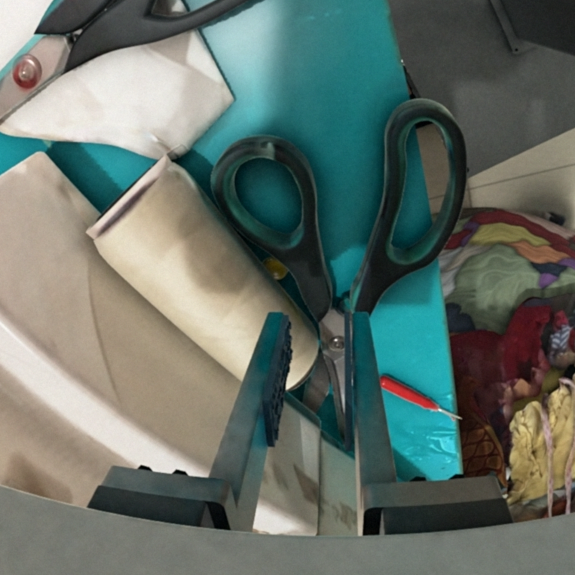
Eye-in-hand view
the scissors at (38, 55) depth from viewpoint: 6in
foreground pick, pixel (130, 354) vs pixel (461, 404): pixel (130, 354)
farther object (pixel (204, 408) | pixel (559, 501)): pixel (559, 501)
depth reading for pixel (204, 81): 7in
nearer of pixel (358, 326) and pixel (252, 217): pixel (358, 326)
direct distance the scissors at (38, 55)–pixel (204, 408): 7in
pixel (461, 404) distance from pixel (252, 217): 24in
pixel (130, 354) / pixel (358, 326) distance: 4in
